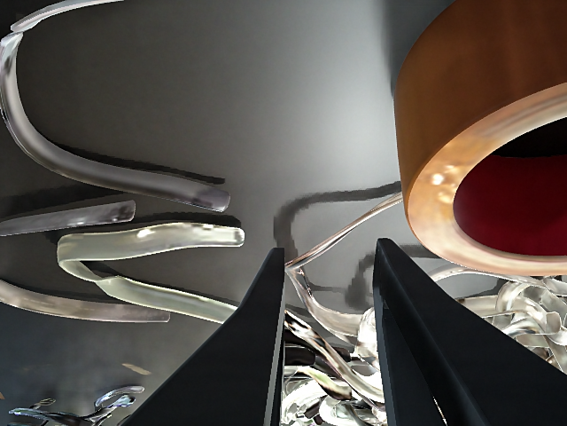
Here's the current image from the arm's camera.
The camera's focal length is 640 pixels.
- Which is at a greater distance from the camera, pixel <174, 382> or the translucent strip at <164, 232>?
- That would be the translucent strip at <164, 232>.
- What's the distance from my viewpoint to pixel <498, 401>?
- It's about 0.080 m away.
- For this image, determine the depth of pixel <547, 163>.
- 0.225 m from the camera.
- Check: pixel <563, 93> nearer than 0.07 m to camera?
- no
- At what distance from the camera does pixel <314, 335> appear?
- The depth is 0.349 m.
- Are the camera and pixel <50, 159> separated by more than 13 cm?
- yes
